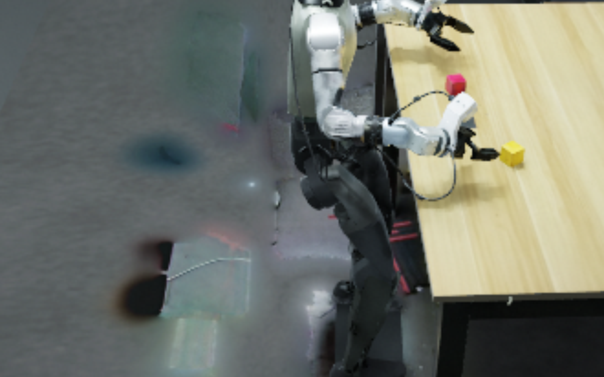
- Give the 3D distance separating pixel x=313, y=260 and pixel x=136, y=333.
- 0.60 m
- Would you say pixel x=535, y=370 lies more than 2 m from where the camera is? (yes/no)
- yes
- Camera distance of pixel x=586, y=118?
- 2.22 m
- For this image, is pixel x=136, y=333 less than 5.9 m away from the camera? (yes/no)
- yes
- Say how far pixel x=535, y=370 is from pixel x=143, y=339.
- 1.11 m
- Need the farther of pixel x=553, y=191 and pixel x=282, y=280 from the camera.
- pixel x=282, y=280
- How far are pixel x=282, y=280 and pixel x=586, y=118 from each other?
- 1.11 m
